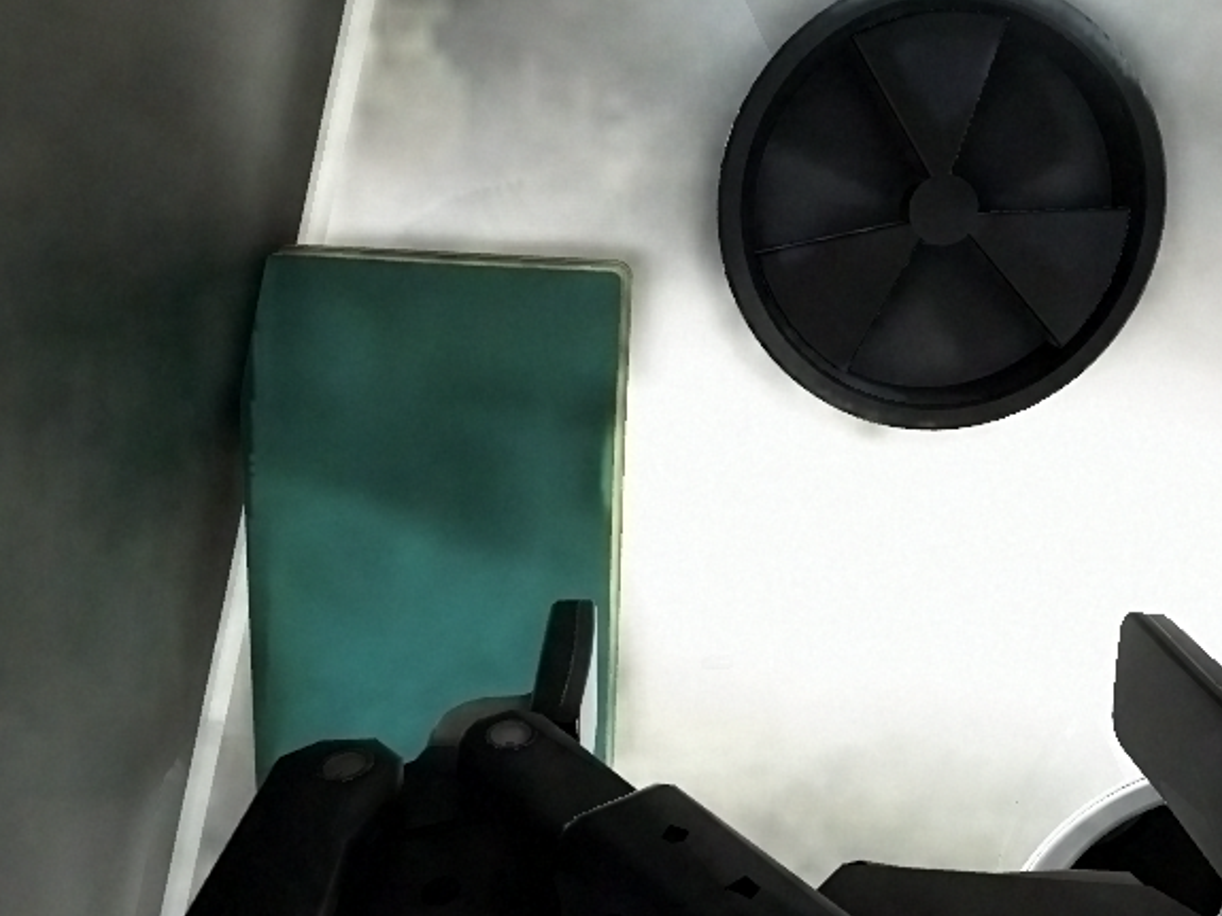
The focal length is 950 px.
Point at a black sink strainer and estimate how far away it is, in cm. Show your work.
Location: (931, 234)
Edge pixels: (778, 364), (1107, 35)
Span in the image = √((1107 - 778)² + (364 - 35)²) = 465 px
Real span ≈ 9.0 cm
Depth = focal length · real span / span in the image = 950 · 9.0 / 465 = 18.4 cm
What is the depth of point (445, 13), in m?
0.188
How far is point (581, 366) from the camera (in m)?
0.185
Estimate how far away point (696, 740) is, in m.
0.221
